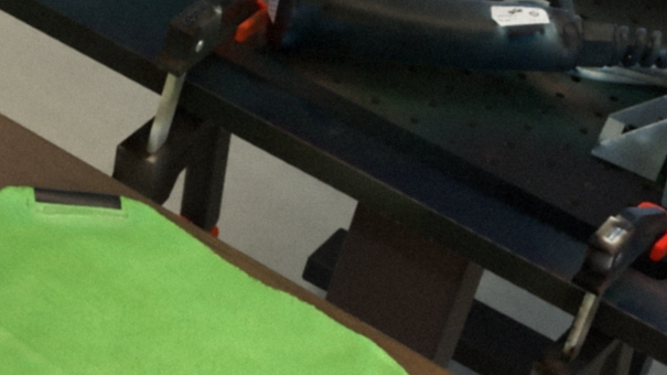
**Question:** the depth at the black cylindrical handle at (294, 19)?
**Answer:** 5.2 ft

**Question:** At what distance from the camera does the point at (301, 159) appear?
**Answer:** 5.2 ft

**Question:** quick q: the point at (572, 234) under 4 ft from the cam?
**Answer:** No

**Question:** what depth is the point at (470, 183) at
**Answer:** 5.2 ft

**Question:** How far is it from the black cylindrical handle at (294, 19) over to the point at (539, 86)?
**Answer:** 0.5 ft

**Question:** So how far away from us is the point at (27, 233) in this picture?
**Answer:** 4.9 ft

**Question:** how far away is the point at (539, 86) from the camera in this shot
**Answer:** 5.5 ft

